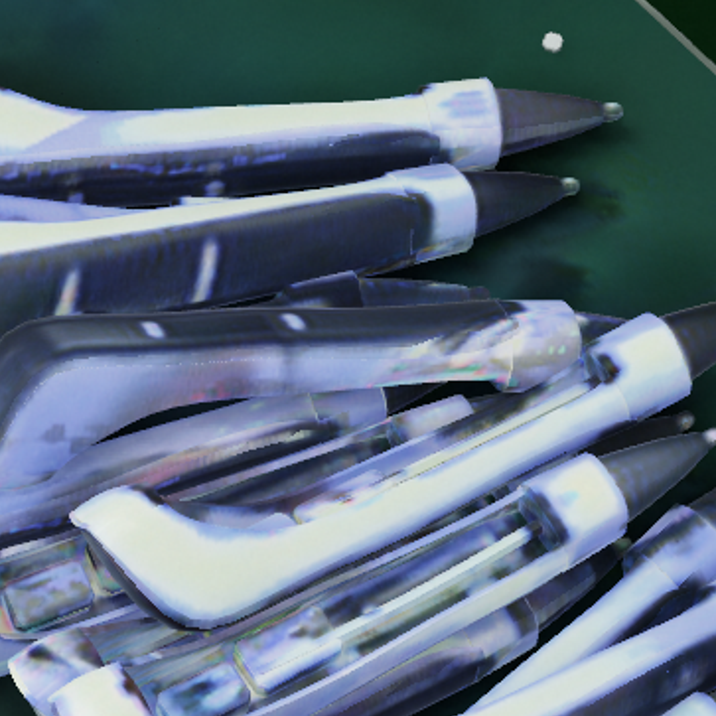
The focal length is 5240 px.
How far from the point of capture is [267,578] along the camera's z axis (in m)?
1.22

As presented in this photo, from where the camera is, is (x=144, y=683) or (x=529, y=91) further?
(x=529, y=91)

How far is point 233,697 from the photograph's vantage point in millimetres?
1202

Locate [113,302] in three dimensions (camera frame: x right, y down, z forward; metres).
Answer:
(-0.058, -0.013, 1.243)

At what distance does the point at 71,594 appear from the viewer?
1.23 metres

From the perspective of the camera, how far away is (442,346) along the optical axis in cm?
124.5

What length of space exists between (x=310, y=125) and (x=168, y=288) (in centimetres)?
6.0

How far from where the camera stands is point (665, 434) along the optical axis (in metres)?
1.26

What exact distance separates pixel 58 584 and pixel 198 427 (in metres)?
0.05

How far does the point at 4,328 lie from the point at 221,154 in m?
0.08

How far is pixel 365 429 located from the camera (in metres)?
1.26

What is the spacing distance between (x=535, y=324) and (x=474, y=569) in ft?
0.22

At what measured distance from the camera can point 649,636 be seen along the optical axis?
1.23m

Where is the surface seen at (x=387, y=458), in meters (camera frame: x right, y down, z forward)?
(0.007, 0.024, 1.246)

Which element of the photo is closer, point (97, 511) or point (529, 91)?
point (97, 511)

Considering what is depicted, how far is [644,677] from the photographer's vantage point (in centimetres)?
121.8
